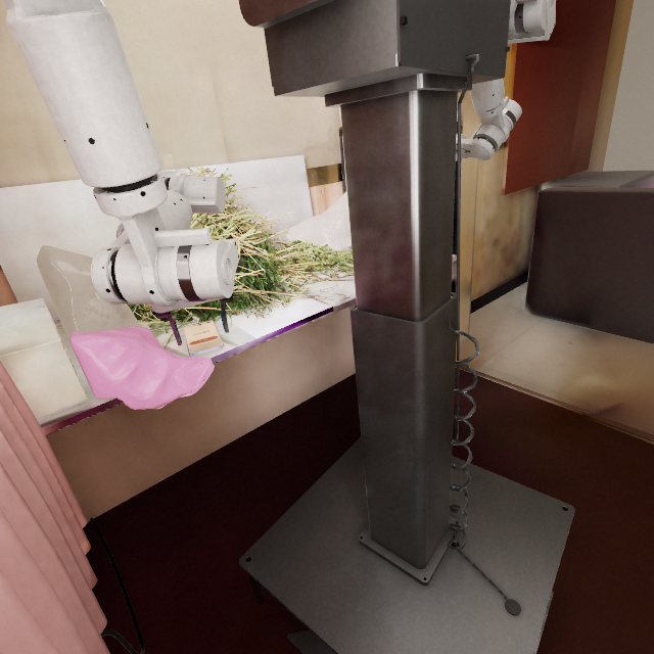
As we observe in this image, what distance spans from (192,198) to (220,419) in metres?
1.175

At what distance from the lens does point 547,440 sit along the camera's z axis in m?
1.495

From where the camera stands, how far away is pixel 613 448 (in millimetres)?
1428

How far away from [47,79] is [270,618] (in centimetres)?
121.7

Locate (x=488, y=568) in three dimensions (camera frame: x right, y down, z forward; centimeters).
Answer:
(34.0, 50.7, 81.2)

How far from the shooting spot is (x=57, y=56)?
0.929 ft

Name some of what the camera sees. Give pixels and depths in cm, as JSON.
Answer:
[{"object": "pink plastic bag", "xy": [134, 376], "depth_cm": 72.5}, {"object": "smartphone", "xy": [194, 336], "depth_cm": 90.6}]

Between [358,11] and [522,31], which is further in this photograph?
[522,31]

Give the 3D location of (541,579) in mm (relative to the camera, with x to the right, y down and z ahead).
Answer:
(432, 510, 781)

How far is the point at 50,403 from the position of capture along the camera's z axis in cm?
68.3

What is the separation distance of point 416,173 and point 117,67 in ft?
1.106

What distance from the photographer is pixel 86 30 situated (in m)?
0.283

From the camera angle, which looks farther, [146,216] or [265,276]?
[265,276]

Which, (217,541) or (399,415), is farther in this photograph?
(217,541)

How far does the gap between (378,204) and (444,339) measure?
0.811 ft

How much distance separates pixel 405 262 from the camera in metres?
0.552

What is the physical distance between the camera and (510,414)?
5.425 feet

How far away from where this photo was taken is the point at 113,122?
318 millimetres
